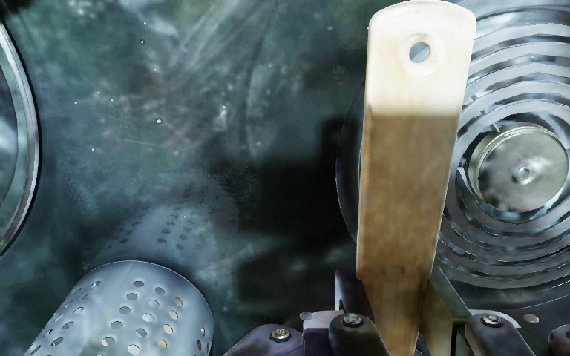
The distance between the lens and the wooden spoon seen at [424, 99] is 12.4 centimetres.
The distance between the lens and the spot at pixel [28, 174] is 33.3 centimetres.
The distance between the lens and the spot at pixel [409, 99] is 12.4 centimetres.
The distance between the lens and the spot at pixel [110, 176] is 34.3 centimetres.
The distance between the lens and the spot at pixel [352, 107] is 31.7 centimetres.
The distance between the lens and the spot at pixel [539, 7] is 29.7 centimetres.
